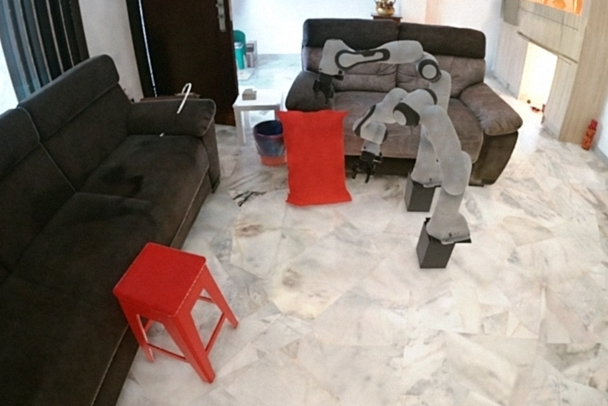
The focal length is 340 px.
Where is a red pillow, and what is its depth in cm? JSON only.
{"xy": [315, 180], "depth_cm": 189.7}
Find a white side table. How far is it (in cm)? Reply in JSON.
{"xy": [266, 95], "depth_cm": 256.7}
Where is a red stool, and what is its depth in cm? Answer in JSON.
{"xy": [172, 279], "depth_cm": 99.2}
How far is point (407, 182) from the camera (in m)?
1.93
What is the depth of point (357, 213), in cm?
192.5
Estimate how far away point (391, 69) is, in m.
2.26
